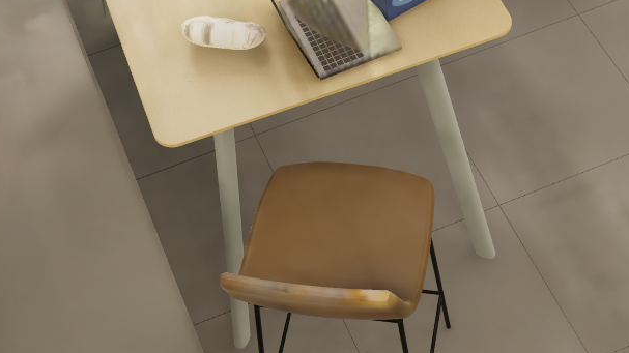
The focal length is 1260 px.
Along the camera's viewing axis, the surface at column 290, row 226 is 10.2 feet out.
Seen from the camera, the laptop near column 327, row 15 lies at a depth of 10.2 feet.
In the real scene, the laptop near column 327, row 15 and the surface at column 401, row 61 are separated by 0.8 feet, point to point.
